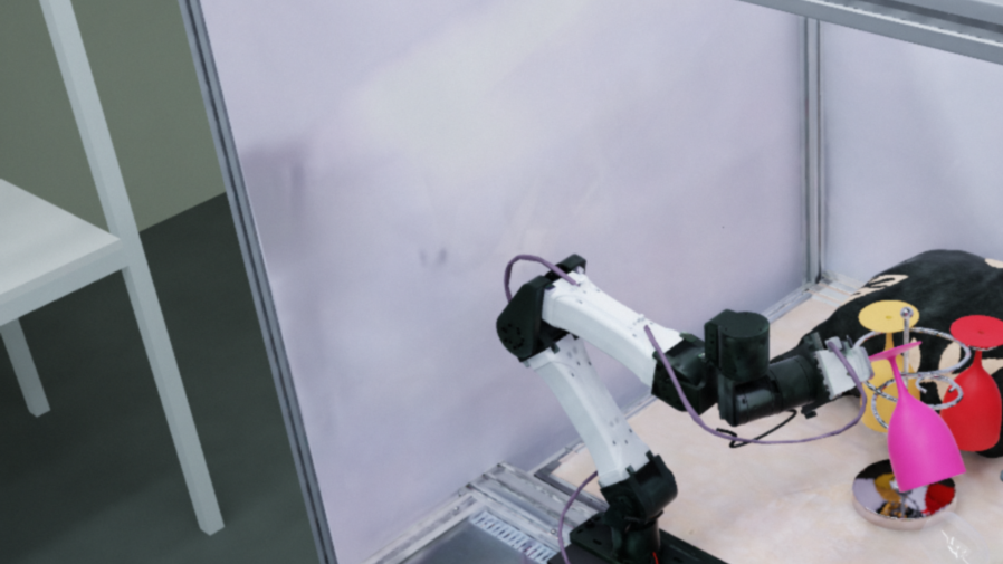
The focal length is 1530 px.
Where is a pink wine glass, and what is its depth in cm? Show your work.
Position in the image: (920, 460)
Endpoints: (891, 349), (933, 483)
Size in pixels = sqrt((933 - 891)^2 + (483 - 349)^2) = 140 px
Physical size: about 16.7 cm
Depth = focal length * physical size / size in pixels = 1530 * 16.7 / 140 = 182.5 cm
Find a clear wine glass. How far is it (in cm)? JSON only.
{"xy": [948, 539], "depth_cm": 194.7}
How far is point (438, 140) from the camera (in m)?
1.965
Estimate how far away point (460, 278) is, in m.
2.085
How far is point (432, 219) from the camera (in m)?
2.008
